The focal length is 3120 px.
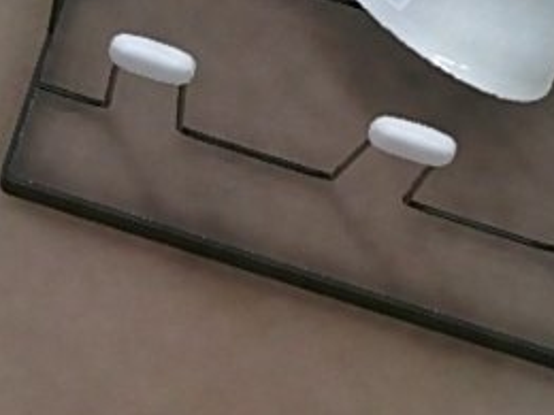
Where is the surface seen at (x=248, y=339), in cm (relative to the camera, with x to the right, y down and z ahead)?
(-0.9, 4.2, 99.3)

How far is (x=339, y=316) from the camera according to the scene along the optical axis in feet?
3.278

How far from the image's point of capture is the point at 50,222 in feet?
3.265

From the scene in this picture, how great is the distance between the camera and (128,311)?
39.00 inches

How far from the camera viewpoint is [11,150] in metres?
0.983

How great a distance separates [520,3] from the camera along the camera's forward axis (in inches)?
35.15

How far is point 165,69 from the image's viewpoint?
842 millimetres

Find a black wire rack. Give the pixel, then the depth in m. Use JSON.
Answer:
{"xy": [154, 115], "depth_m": 1.007}

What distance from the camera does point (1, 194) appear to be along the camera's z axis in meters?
0.996

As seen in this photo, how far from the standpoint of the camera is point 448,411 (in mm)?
995

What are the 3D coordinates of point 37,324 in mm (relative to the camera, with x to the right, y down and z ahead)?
(-76, 37, 986)
